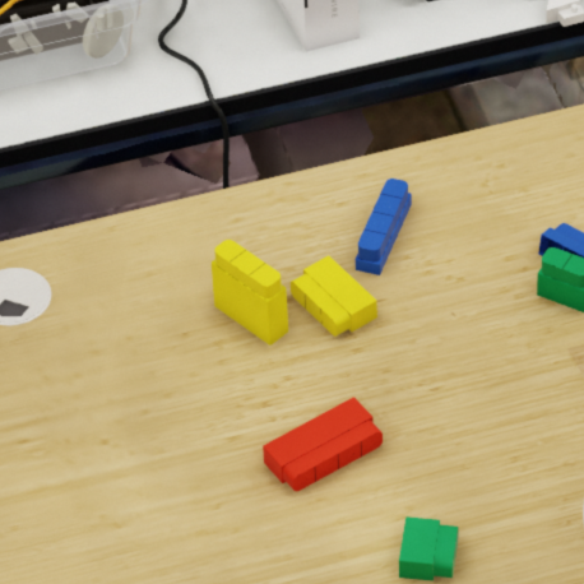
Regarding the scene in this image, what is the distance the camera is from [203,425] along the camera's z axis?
3.700 m

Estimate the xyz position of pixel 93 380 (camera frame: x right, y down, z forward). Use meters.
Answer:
(-0.231, 0.103, 3.754)

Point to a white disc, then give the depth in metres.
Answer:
[35,296], 3.846 metres

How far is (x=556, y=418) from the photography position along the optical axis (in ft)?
12.094

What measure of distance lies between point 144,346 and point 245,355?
0.395ft

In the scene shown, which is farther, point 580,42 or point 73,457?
point 580,42

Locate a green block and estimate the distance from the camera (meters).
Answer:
(570, 286), 3.777 meters

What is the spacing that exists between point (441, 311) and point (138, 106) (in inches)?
19.39

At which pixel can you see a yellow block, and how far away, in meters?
(332, 286), 3.799 meters

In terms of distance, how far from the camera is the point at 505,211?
3.918 metres

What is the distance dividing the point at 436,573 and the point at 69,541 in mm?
414

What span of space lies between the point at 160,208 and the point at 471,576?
2.246ft

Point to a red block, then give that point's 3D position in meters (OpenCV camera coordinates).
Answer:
(338, 425), at (0.053, 0.151, 3.650)

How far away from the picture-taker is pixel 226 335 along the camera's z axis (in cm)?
379.4

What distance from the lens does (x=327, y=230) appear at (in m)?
3.907

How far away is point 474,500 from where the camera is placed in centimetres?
360.8

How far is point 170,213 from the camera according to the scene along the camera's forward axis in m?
3.937

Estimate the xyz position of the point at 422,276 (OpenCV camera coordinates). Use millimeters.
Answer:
(156, -19, 3849)

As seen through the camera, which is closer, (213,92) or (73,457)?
(73,457)

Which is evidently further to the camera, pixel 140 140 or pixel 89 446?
pixel 140 140

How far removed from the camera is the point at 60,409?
372.4cm
